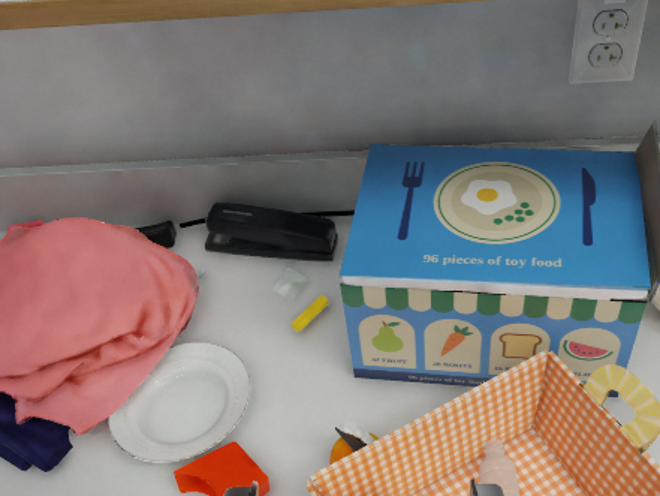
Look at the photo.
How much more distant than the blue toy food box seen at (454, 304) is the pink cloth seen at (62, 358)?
139 mm more distance.

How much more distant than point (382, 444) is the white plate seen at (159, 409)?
163 mm more distance.

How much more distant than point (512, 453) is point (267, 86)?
123 mm more distance.

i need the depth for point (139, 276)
938 mm or so.

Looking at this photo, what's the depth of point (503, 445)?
Maybe 821 mm.

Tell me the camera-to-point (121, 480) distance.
Somewhere near 857 mm.

